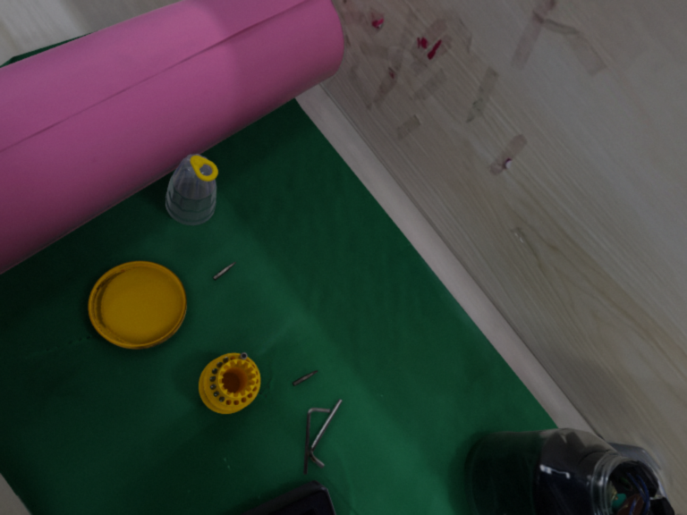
At what distance from the camera does the yellow jar lid at <123, 308> appear?
a: 16 inches
b: 10 inches
c: 7 inches
d: 25 inches
=> a
Give me the range from the camera to the yellow bit container at <243, 382>.
a: 6 inches
b: 10 inches
c: 16 inches
d: 25 inches
=> c
If you stretched a string from the yellow jar lid at <123, 308> straight to the yellow bit container at <243, 382>, how long would it be?
a: 5 inches
b: 1 inch
c: 3 inches
=> a
What distance separates the surface at <219, 83> from the clear cover at <198, 199>?
a: 3 inches
b: 4 inches
=> b
How far does the camera sit from the clear cover at <198, 199>?
a: 27 inches
b: 16 inches
=> b
Find the depth of the surface at <411, 418>.
a: 19 inches
b: 6 inches
c: 32 inches
d: 11 inches
=> a
